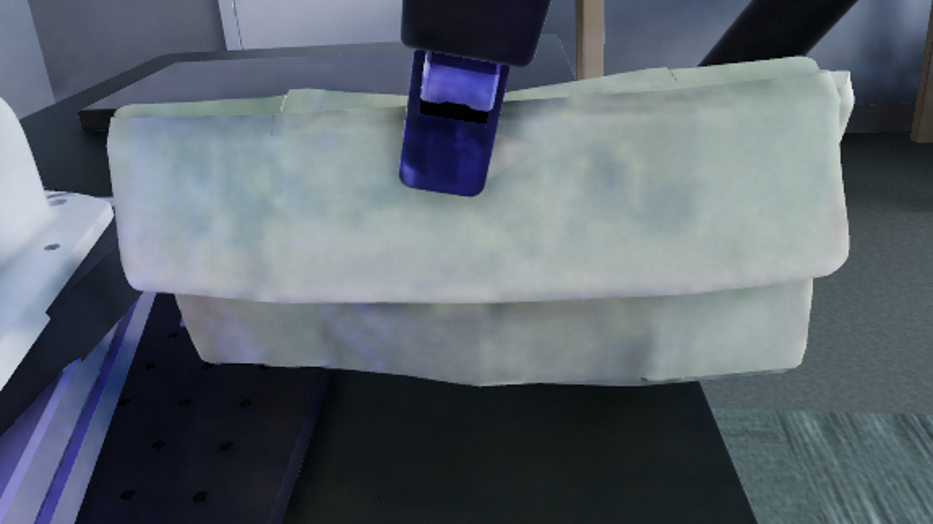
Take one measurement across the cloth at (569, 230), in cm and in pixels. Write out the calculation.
Real size ≈ 19.4 cm
Edges: (121, 260), (846, 213)
Apparent size = √((846 − 121)² + (260 − 213)²) = 727 px
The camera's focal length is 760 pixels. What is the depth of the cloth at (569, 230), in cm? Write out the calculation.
Depth = focal length × real size / apparent size = 760 × 19.4 / 727 = 20.3 cm
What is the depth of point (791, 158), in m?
0.20
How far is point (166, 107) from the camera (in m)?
0.21
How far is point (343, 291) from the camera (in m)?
0.21
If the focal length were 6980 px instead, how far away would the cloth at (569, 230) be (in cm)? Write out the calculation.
Depth = focal length × real size / apparent size = 6980 × 19.4 / 727 = 186.3 cm
